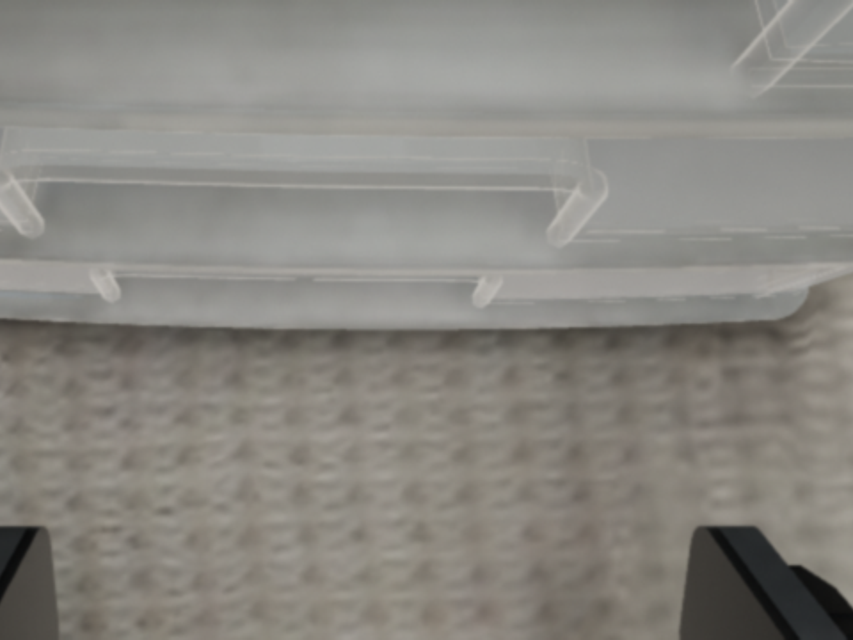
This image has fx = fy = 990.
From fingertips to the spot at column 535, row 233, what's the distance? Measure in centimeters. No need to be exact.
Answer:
~5cm
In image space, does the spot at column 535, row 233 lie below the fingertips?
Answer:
no
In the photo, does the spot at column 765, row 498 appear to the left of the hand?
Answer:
no
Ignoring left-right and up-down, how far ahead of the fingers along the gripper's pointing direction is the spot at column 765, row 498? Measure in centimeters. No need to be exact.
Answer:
~6cm
